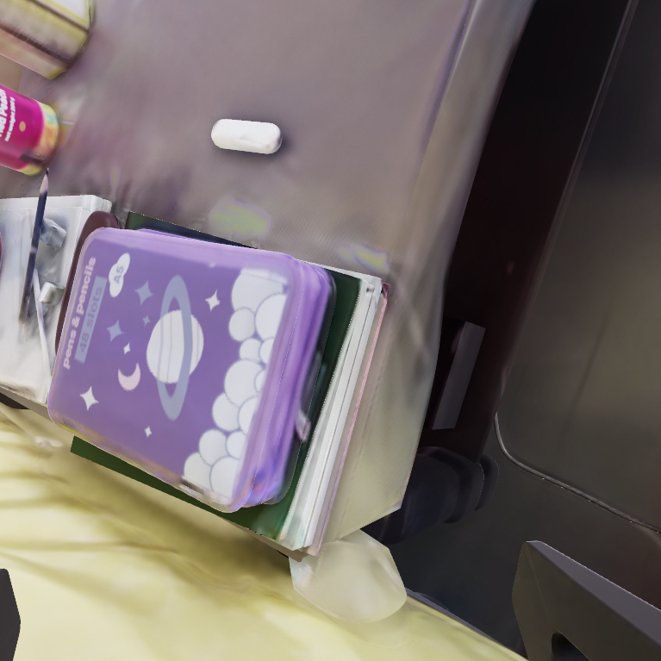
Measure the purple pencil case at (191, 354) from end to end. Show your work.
True size: about 18.2 cm
Endpoints: (164, 481), (215, 243)
Size in pixels = sqrt((215 - 164)^2 + (481 - 243)^2) = 243 px
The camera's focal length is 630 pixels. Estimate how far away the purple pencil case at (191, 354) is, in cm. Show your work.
Depth = focal length * true size / size in pixels = 630 * 18.2 / 243 = 47.2 cm
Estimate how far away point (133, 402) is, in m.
0.485
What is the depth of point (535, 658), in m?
0.104
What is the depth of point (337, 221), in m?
0.491
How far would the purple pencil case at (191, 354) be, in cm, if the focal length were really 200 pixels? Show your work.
Depth = focal length * true size / size in pixels = 200 * 18.2 / 243 = 15.0 cm
